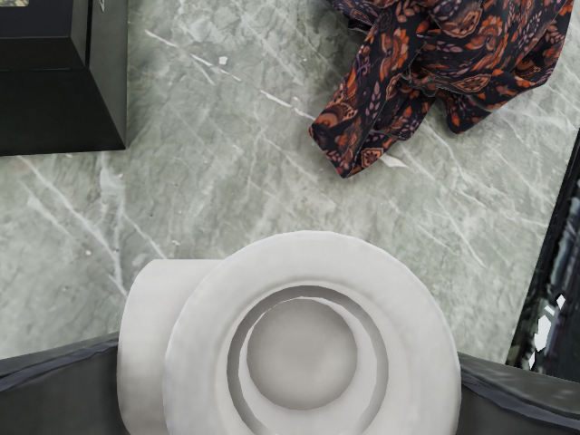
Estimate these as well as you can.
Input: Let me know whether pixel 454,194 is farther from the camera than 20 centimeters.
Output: Yep
